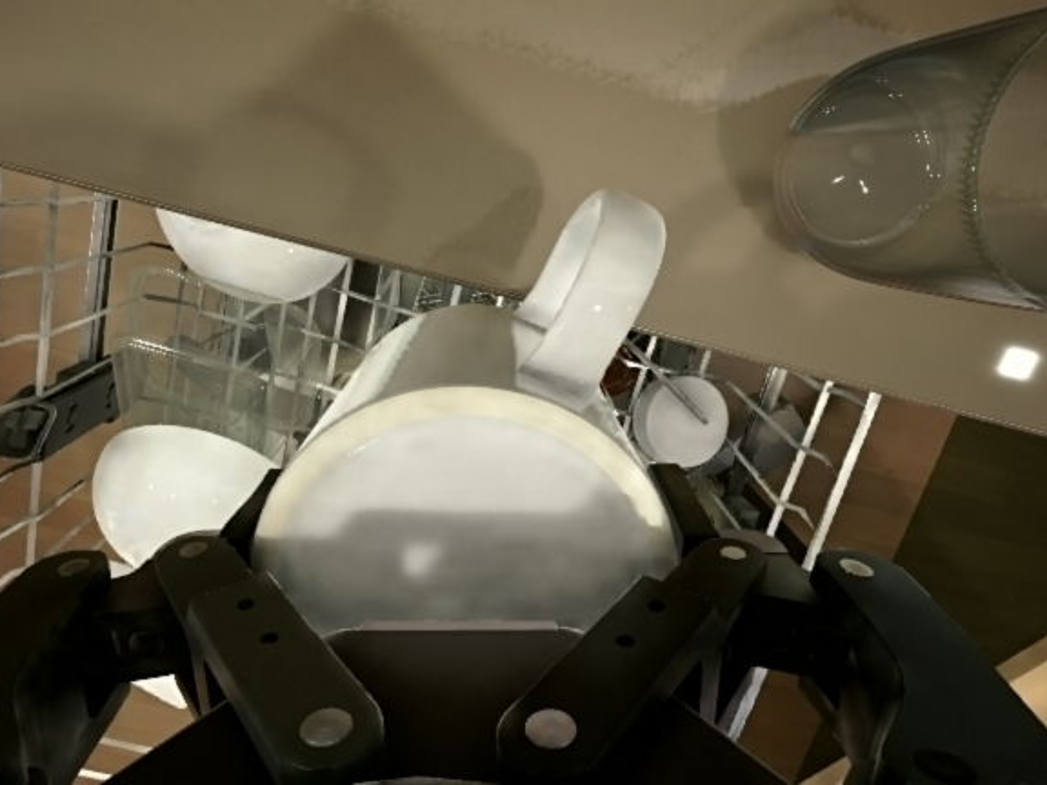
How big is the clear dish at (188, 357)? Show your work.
Actual size ≈ 14.2 cm
Opposite edges: (111, 340), (316, 382)
Size in pixels = √((316 − 111)² + (382 − 340)²) = 209 px
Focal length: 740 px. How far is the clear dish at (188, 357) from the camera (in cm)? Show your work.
Distance from the camera = focal length × actual size / size in pixels = 740 × 14.2 / 209 = 50.3 cm
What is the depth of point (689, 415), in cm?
58.9
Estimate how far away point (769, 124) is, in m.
0.26
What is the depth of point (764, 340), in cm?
27.8
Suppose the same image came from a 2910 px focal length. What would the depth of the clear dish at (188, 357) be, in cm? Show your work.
Distance from the camera = focal length × actual size / size in pixels = 2910 × 14.2 / 209 = 197.7 cm
